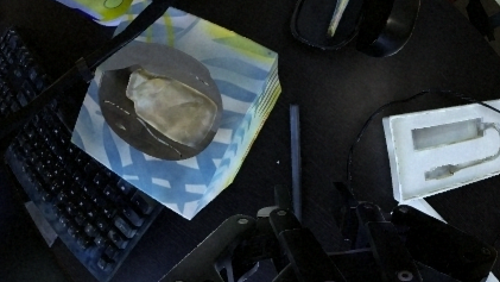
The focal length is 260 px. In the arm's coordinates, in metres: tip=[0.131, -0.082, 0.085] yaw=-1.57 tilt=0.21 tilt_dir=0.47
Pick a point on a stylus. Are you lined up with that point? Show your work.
Stylus: pixel (298, 187)
Where the gripper would land: (299, 174)
Gap right in the image ≈ -0.001 m
Gap up in the image ≈ -0.013 m
Image right, in the arm's axes = (cos(yaw), sin(yaw)) = (cos(-1.57), sin(-1.57)) = (0.001, -1.000)
Image up, in the arm's axes = (-sin(yaw), cos(yaw)) = (1.000, 0.001)
Move = gap right × image right + gap up × image up = -0.001 × (0.001, -1.000) + (-0.013) × (1.000, 0.001) = (-0.013, 0.001) m
New position = tip + move = (0.131, -0.082) + (-0.013, 0.001) = (0.118, -0.081) m
Distance to move = √((-0.013)² + 0.001²) = 0.013 m
Lined up (within 0.02 m)? 0.013 < 0.02, so yes
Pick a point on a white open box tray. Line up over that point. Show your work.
White open box tray: pixel (470, 132)
Where the gripper would land: (299, 174)
Gap right in the image ≈ 0.217 m
Gap up in the image ≈ 0.047 m
Image right, in the arm's axes = (cos(yaw), sin(yaw)) = (cos(-1.57), sin(-1.57)) = (0.001, -1.000)
Image up, in the arm's axes = (-sin(yaw), cos(yaw)) = (1.000, 0.001)
Move = gap right × image right + gap up × image up = 0.217 × (0.001, -1.000) + 0.047 × (1.000, 0.001) = (0.047, -0.217) m
New position = tip + move = (0.131, -0.082) + (0.047, -0.217) = (0.178, -0.299) m
Distance to move = √(0.047² + (-0.217)²) = 0.222 m
Already lined up (within 0.02 m)? 0.222 ≥ 0.02, so no
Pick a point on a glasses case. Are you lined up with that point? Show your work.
Glasses case: pixel (385, 0)
Where the gripper would land: (299, 174)
Gap right in the image ≈ 0.100 m
Gap up in the image ≈ 0.189 m
Image right, in the arm's axes = (cos(yaw), sin(yaw)) = (cos(-1.57), sin(-1.57)) = (0.001, -1.000)
Image up, in the arm's axes = (-sin(yaw), cos(yaw)) = (1.000, 0.001)
Move = gap right × image right + gap up × image up = 0.100 × (0.001, -1.000) + 0.189 × (1.000, 0.001) = (0.189, -0.100) m
New position = tip + move = (0.131, -0.082) + (0.189, -0.100) = (0.320, -0.182) m
Distance to move = √(0.189² + (-0.100)²) = 0.214 m
Lined up (within 0.02 m)? 0.214 ≥ 0.02, so no
